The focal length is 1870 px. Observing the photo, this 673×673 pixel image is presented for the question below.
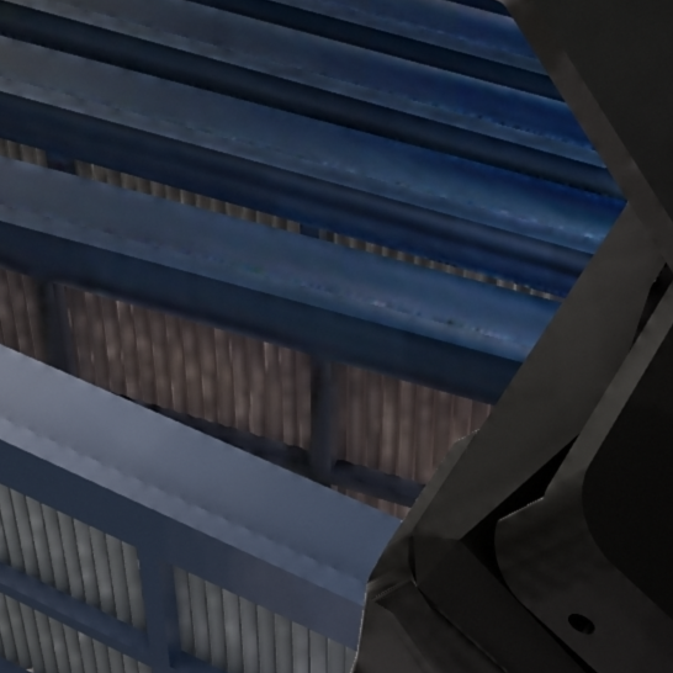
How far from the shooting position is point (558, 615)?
0.528ft

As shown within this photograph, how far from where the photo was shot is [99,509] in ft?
0.928

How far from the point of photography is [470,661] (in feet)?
0.584

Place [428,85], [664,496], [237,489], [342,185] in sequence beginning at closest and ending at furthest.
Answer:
[664,496] < [237,489] < [342,185] < [428,85]

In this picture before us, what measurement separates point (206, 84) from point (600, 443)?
8.19 inches

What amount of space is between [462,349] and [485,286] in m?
0.018

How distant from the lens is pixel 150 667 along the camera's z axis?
0.320m

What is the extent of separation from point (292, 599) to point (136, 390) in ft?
0.269

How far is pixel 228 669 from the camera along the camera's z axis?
0.307m

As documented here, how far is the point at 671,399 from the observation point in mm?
162

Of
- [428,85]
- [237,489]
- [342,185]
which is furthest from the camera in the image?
[428,85]

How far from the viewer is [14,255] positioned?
1.056 feet

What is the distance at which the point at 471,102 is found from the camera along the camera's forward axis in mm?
344

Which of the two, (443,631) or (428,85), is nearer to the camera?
(443,631)

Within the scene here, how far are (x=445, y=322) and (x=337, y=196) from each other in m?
0.034

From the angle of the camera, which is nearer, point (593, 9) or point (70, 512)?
point (593, 9)

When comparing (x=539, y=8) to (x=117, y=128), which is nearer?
(x=539, y=8)

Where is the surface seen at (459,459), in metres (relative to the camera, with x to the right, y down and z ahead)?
(0.012, 0.012, 0.184)

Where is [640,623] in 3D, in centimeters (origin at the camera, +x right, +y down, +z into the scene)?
(2.5, 2.4, 15.6)

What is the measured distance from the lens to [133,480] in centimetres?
27.9

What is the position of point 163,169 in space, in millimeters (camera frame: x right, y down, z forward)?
(-31, -30, 338)

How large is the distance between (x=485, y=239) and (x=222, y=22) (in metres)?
0.077

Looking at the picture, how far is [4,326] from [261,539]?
0.093 m
